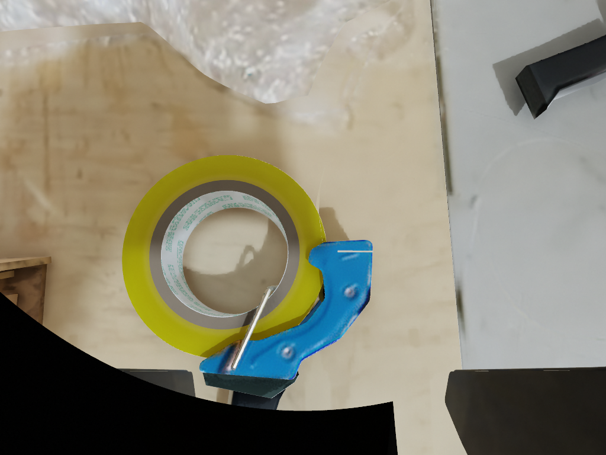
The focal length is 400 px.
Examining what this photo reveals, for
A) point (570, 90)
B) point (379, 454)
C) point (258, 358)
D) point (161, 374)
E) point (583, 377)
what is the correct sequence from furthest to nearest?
point (570, 90) → point (258, 358) → point (161, 374) → point (583, 377) → point (379, 454)

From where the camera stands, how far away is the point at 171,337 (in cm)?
23.3

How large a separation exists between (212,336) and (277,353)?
4.0cm

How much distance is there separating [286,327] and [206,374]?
5.2cm

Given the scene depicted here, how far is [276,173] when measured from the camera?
0.251 m

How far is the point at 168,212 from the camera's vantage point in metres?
0.245

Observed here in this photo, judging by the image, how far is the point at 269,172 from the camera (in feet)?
0.823

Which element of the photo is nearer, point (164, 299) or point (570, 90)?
point (164, 299)

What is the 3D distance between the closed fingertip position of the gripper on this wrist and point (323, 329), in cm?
11.0

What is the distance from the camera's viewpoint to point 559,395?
69 mm

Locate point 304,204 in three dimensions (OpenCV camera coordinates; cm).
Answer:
(0.1, -1.4, 24.8)

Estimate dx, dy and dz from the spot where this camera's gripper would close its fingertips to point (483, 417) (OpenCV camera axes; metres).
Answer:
(0.037, -0.001, -0.023)

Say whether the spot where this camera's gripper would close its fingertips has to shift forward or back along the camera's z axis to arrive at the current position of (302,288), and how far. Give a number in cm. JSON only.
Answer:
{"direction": "forward", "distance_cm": 12.1}

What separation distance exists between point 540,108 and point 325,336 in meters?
0.228

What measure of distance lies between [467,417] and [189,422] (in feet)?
0.349

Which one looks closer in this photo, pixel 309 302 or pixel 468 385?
pixel 468 385

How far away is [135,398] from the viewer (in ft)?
0.053

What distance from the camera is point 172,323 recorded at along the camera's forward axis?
0.768 ft

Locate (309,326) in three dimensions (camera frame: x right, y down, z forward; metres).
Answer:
(0.004, 0.056, 0.228)

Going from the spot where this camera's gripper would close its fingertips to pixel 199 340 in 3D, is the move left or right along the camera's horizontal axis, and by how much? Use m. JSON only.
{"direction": "left", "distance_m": 0.065}

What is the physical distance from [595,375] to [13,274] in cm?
33.0

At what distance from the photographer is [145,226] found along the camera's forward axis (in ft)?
0.800

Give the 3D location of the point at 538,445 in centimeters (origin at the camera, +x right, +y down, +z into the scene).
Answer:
(4.4, 4.0, 7.5)

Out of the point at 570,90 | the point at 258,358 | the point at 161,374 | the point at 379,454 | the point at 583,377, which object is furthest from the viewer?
the point at 570,90

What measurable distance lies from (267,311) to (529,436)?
171 mm

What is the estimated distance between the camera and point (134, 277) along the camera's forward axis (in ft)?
0.782

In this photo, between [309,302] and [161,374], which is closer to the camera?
[161,374]
